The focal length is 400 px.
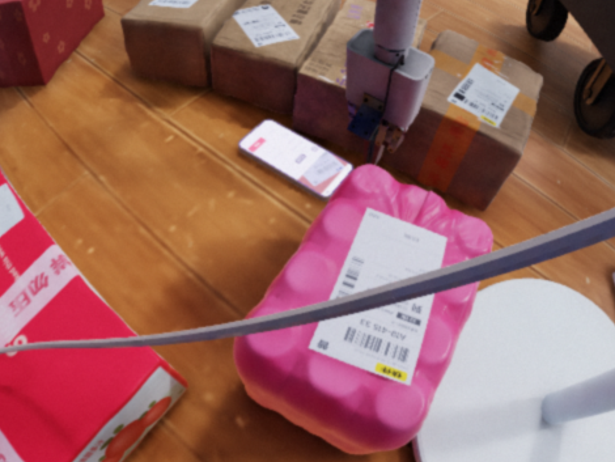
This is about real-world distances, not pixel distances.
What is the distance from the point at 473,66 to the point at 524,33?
58.3 centimetres

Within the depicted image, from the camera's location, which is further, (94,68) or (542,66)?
(542,66)

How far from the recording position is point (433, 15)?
2.896 feet

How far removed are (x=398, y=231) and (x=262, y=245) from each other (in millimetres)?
225

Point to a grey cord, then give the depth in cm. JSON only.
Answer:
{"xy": [497, 262], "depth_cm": 6.9}

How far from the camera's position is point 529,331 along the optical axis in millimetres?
422

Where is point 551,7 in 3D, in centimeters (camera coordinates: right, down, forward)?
(61.0, -55.8, 77.5)

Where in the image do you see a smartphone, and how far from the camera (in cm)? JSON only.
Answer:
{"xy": [272, 148], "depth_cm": 57.7}

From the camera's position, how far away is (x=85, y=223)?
19.65 inches

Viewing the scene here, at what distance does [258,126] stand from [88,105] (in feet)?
1.052

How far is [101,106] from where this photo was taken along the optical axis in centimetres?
62.0

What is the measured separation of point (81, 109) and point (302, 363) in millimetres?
608

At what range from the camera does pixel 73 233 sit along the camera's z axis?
48.9cm

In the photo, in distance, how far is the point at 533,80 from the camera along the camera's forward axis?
0.539m

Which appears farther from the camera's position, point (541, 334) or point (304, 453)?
point (541, 334)

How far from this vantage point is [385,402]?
250 mm

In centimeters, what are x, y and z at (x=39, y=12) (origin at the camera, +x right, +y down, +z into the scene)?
(-48.5, -38.6, 54.1)

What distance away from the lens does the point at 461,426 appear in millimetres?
364

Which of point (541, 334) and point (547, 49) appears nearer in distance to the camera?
point (541, 334)
